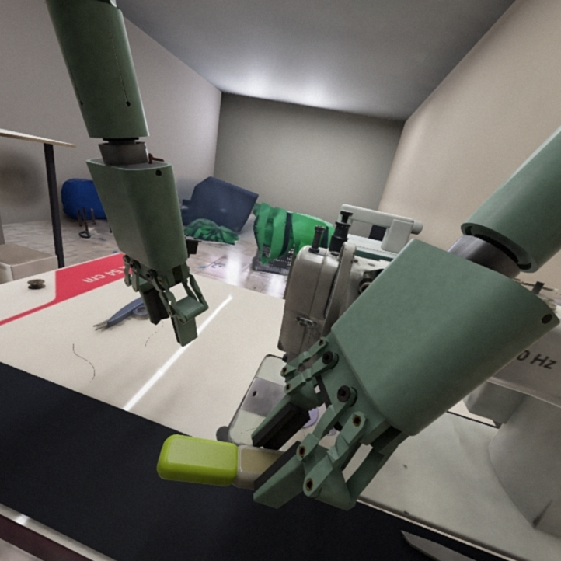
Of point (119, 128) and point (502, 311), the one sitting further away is point (119, 128).
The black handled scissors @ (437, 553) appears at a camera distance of 240 millimetres.
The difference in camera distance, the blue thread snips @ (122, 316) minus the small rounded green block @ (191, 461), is 280 millimetres.
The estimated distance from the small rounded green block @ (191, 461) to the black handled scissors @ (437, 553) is 238 millimetres.
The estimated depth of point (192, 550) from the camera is 214 millimetres.
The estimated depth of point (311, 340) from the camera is 304 millimetres.
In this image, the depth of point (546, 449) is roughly 283 millimetres.
